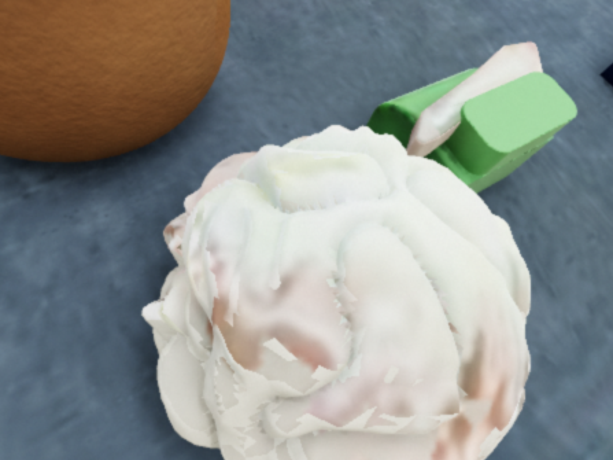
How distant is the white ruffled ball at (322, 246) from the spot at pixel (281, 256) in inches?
Looks like 0.4 inches.
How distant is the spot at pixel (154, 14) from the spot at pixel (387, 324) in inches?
Looks like 4.5 inches.
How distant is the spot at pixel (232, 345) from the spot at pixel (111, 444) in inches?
Looks like 3.9 inches.
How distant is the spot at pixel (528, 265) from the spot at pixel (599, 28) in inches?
Looks like 9.0 inches.
